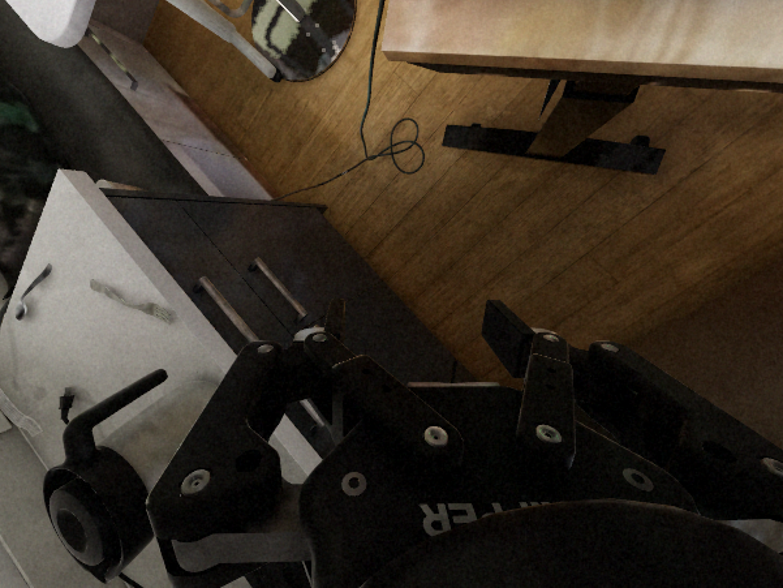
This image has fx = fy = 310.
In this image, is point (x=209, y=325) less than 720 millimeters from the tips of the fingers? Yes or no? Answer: yes
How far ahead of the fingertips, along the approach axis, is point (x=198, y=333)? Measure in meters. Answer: 0.28 meters
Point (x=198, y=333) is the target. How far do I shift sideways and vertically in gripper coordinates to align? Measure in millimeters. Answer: 279 millimeters to the left and 169 millimeters down
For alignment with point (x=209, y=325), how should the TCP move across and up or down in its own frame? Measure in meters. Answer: 0.27 meters to the left and 0.17 meters down
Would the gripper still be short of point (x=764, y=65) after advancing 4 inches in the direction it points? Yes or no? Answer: yes
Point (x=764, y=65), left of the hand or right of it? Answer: right
